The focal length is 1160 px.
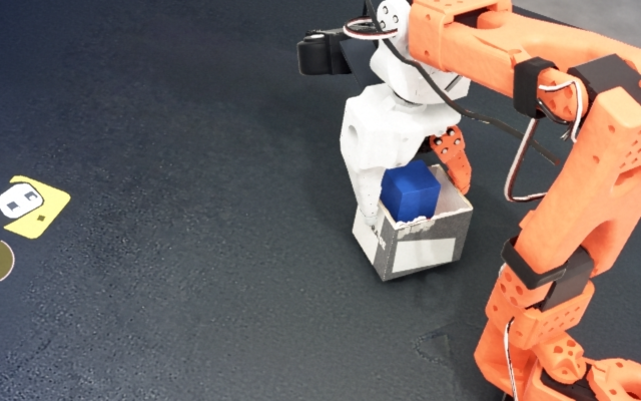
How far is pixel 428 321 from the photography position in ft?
2.565

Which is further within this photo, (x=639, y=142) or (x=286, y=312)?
(x=286, y=312)

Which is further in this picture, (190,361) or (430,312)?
(430,312)

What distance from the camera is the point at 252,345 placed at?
29.36 inches

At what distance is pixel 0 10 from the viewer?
94.4 cm

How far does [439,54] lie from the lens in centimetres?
63.7

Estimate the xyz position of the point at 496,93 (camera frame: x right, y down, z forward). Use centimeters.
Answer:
(14.6, -8.8, 96.5)

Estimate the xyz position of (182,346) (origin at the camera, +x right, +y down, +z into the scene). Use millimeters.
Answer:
(-87, 92, 737)

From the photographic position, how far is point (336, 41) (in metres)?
0.751

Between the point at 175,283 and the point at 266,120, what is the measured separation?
180 mm

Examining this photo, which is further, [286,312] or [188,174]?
[188,174]

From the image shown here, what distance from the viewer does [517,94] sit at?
58.3 centimetres

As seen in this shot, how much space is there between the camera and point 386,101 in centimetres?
71.7

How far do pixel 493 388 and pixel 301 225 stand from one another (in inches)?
7.05

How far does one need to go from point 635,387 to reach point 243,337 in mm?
245

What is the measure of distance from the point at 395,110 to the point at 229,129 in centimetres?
20.5

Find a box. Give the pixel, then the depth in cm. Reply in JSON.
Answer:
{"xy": [446, 228], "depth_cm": 78.0}

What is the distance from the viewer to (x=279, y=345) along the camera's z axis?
2.457 feet
